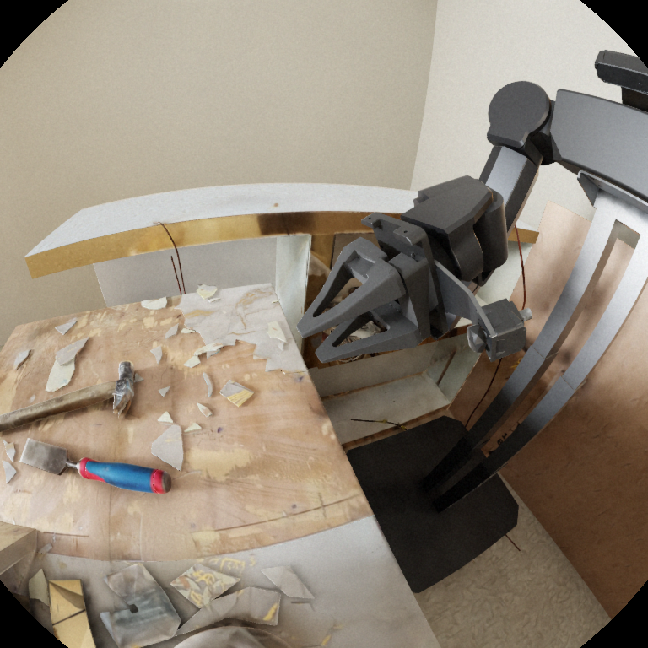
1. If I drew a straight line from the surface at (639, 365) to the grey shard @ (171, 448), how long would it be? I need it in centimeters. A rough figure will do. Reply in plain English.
Close to 127 centimeters.
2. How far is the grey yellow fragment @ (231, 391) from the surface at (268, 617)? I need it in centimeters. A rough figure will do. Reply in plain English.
Just about 27 centimeters.
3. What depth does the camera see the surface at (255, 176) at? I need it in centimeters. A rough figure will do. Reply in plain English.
The depth is 156 centimeters.
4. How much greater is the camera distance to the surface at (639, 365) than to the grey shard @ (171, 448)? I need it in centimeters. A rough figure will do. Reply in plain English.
The surface at (639, 365) is 25 centimeters farther back.
